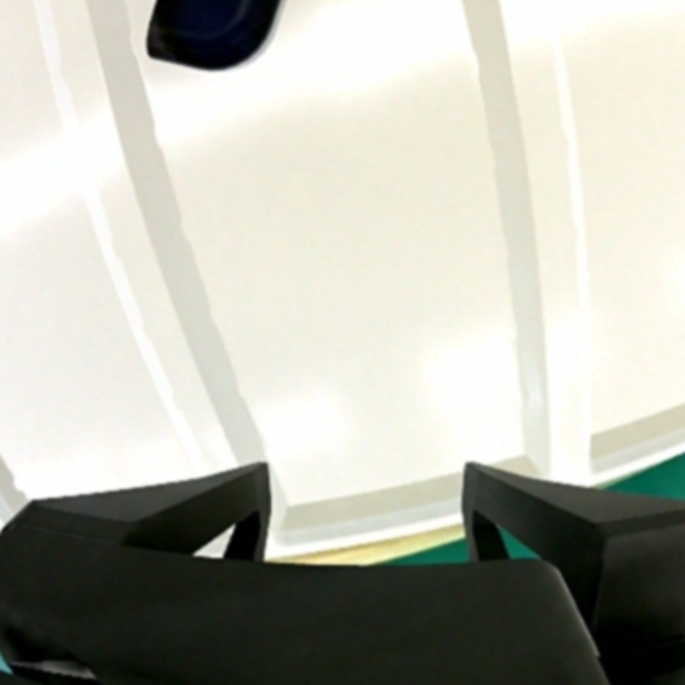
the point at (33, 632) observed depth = 5 centimeters.
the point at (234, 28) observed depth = 11 centimeters.
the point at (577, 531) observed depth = 6 centimeters.
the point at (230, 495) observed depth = 10 centimeters.
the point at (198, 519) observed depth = 8 centimeters.
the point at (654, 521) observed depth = 6 centimeters.
